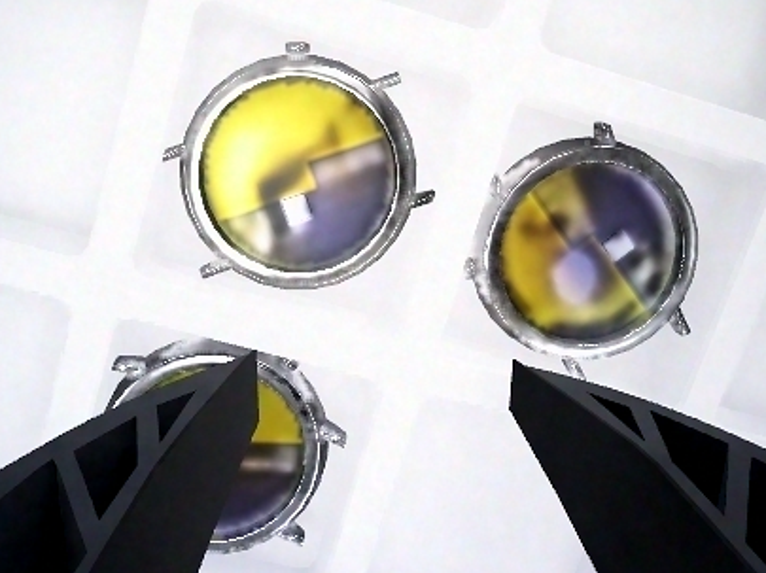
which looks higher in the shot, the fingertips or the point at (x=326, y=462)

the fingertips

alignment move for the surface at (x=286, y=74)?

left by 2.2 centimeters, up by 5.9 centimeters

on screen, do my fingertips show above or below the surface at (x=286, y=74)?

below

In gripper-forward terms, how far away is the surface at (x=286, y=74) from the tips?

3.1 centimeters

